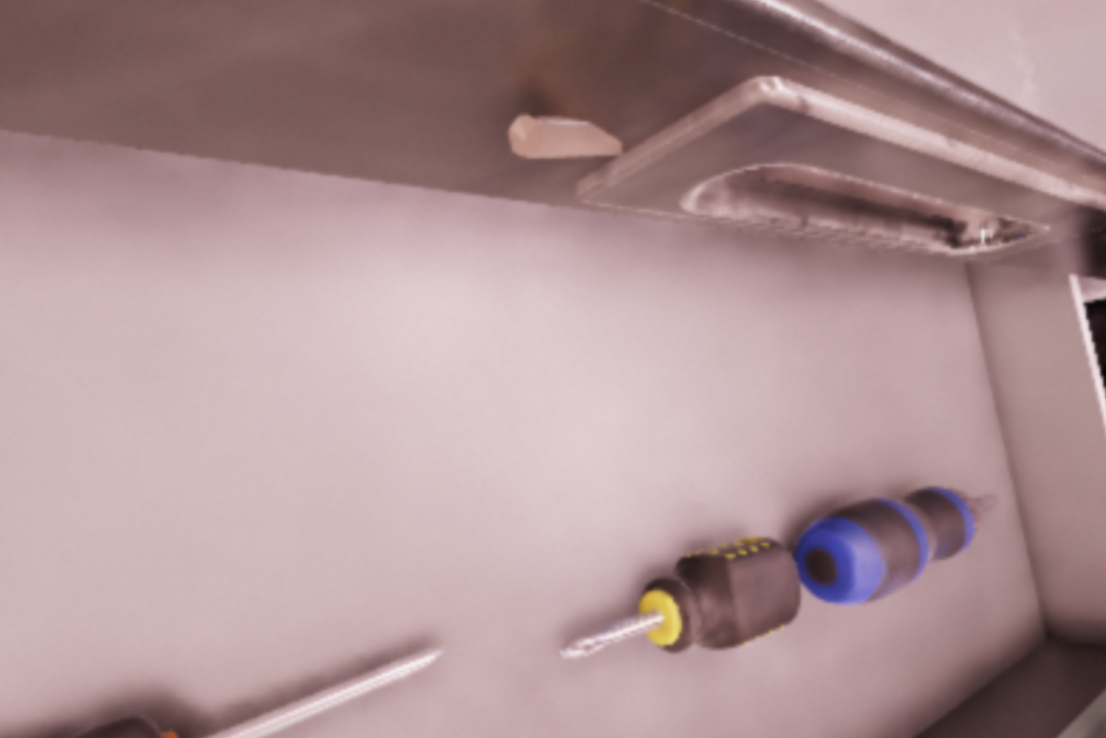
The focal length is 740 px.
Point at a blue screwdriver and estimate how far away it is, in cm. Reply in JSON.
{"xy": [946, 524], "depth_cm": 33.1}
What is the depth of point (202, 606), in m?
0.169
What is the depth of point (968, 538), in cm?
34.3
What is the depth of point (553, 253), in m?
0.258
